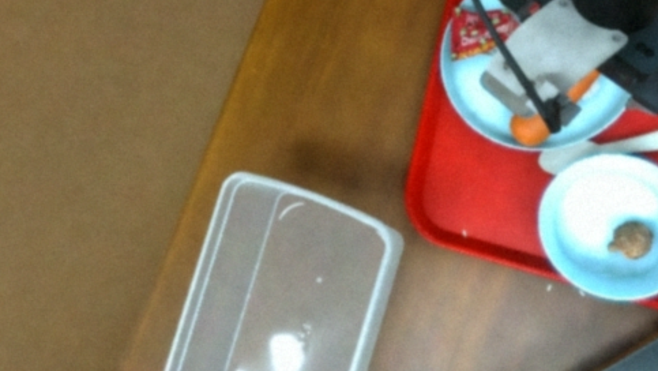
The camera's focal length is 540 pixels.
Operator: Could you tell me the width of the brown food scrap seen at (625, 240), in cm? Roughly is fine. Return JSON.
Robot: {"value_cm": 3}
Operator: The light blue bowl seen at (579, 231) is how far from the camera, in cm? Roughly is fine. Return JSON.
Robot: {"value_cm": 50}
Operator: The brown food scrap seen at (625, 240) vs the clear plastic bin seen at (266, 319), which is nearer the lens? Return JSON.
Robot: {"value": "brown food scrap"}
